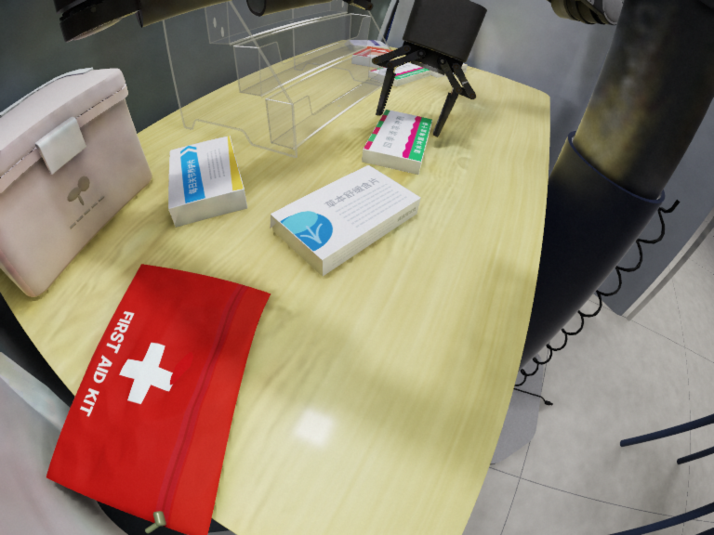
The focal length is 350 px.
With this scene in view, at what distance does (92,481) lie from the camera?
0.157 meters

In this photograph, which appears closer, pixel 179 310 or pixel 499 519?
pixel 179 310

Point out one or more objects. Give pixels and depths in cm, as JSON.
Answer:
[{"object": "pink storage box", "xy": [69, 118], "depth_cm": 22.6}]

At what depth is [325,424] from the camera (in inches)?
8.41

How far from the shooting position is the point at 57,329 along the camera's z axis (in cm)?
23.1

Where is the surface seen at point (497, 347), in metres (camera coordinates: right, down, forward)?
(0.113, 0.065, 0.259)

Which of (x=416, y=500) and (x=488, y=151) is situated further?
(x=488, y=151)

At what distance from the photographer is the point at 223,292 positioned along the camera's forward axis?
10.48 inches

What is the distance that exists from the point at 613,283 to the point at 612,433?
562 millimetres

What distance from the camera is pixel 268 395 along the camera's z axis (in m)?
0.223

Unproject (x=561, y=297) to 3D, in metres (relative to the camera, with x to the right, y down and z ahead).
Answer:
(0.341, 0.050, 0.512)

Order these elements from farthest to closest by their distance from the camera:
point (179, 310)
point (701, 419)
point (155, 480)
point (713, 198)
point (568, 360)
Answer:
point (568, 360) → point (713, 198) → point (701, 419) → point (179, 310) → point (155, 480)

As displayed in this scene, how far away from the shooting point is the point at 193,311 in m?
0.250

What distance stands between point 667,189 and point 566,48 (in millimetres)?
546

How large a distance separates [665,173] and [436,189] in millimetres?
318

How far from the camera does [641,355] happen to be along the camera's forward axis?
1.063 metres

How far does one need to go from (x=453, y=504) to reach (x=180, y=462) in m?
0.176

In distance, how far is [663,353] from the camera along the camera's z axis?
3.500ft
